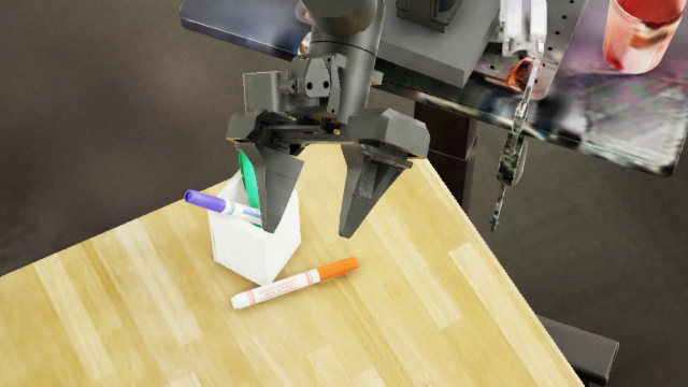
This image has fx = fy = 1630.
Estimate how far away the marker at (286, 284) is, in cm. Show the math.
Actual span: about 9.4 cm
Edges: (232, 303), (319, 274)
Apparent span = sqrt((319 - 232)^2 + (303 - 274)^2) = 92 px
Distance = focal length * actual span / apparent span = 1630 * 9.4 / 92 = 166.5 cm
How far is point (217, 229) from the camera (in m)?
1.645
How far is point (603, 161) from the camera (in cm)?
270.4
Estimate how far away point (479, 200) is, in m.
2.661
